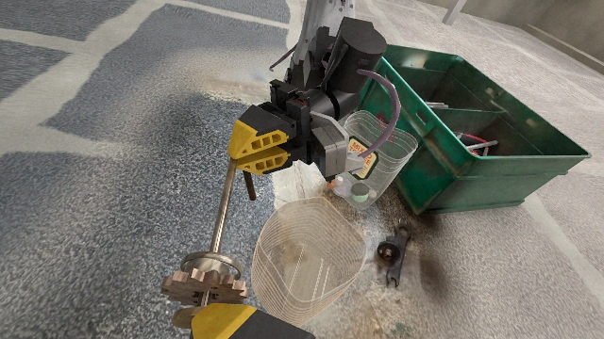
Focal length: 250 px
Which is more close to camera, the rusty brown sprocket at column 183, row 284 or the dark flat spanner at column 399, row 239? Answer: The rusty brown sprocket is closer.
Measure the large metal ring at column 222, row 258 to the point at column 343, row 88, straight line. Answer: I'd say 24 cm.
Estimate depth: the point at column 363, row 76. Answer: The depth is 30 cm.
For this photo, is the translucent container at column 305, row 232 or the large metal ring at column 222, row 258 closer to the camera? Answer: The large metal ring sits closer.
